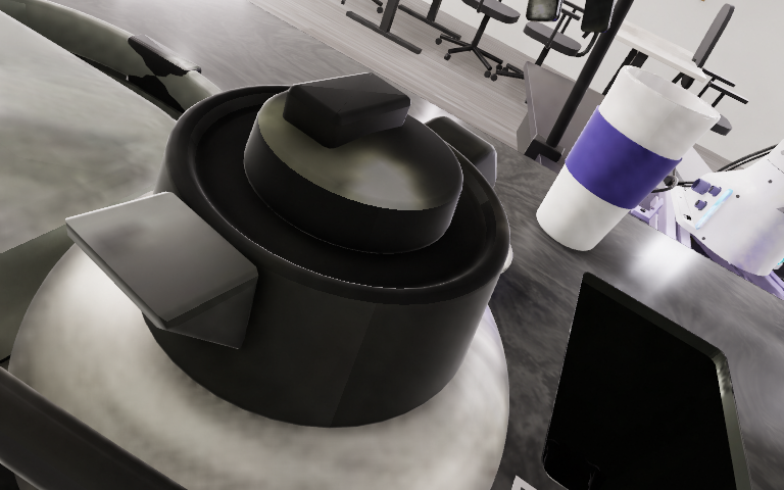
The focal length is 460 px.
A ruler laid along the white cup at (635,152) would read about 17 cm.
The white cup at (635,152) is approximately 8 cm in width.
